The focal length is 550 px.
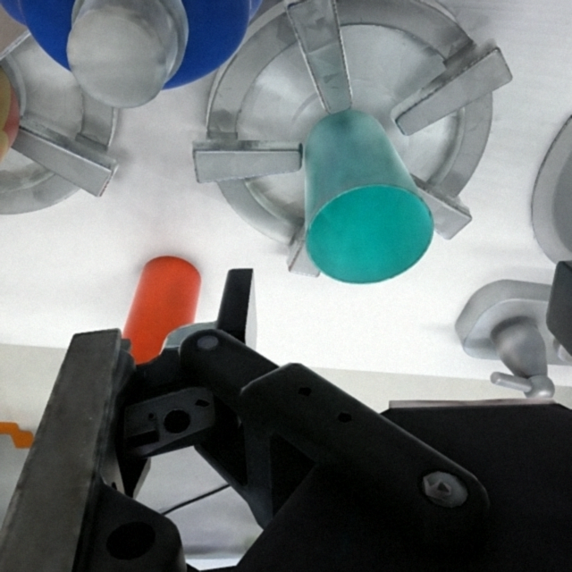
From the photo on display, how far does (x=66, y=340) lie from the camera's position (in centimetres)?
34.8

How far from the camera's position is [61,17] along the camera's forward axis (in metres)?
0.12

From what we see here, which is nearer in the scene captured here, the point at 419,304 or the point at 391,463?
the point at 391,463

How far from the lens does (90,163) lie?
234 mm

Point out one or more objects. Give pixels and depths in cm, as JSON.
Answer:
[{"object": "faucet handle", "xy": [531, 368], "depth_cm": 31.5}, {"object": "teal cup", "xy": [345, 211], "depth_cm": 24.8}]

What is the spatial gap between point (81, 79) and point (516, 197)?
0.808ft

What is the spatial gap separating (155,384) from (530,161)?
0.24 meters

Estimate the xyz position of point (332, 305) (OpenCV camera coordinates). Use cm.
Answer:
(2.9, 1.2, 34.1)

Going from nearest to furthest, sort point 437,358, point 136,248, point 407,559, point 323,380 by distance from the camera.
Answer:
1. point 407,559
2. point 323,380
3. point 136,248
4. point 437,358

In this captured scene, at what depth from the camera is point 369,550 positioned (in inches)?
2.79

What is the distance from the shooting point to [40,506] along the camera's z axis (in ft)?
0.23

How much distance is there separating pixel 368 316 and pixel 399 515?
282 mm

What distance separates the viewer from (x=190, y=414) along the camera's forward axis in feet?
0.37

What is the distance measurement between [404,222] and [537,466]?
0.15m

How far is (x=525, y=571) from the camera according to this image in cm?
6.7

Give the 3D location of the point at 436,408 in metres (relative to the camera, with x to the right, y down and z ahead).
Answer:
(0.027, 0.022, 0.097)

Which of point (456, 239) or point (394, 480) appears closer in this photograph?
point (394, 480)

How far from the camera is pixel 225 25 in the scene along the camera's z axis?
13.6 centimetres
